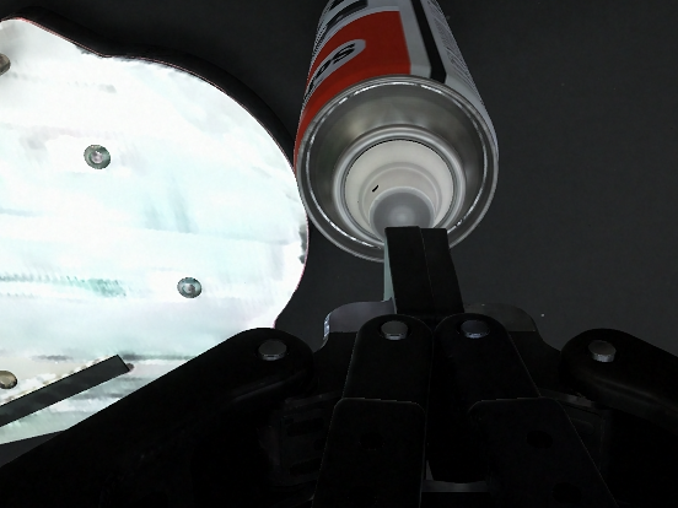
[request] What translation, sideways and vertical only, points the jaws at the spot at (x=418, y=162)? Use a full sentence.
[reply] Along its own axes, the gripper should go toward the spot at (x=418, y=162) by 0.1 inches to the right and 0.7 inches up.
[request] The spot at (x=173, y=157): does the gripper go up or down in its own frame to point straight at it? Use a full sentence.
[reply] To aim directly at the spot at (x=173, y=157), the end effector must shift, in its own frame, down.
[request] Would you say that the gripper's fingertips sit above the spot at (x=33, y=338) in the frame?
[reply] Yes.
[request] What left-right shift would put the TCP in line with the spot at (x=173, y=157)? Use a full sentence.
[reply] Measured left/right from the fingertips, the spot at (x=173, y=157) sits 3.4 inches to the left.
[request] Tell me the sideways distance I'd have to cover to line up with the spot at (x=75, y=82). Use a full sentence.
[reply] The TCP must translate sideways to align with the spot at (x=75, y=82), by 4.8 inches to the left.
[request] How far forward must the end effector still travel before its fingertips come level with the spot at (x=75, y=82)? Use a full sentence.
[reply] Ignoring sideways offset, the spot at (x=75, y=82) is ahead of the fingertips along the gripper's axis by 6.1 inches.
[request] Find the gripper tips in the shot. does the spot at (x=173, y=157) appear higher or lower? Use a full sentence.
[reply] In the shot, the spot at (x=173, y=157) appears higher than the gripper tips.
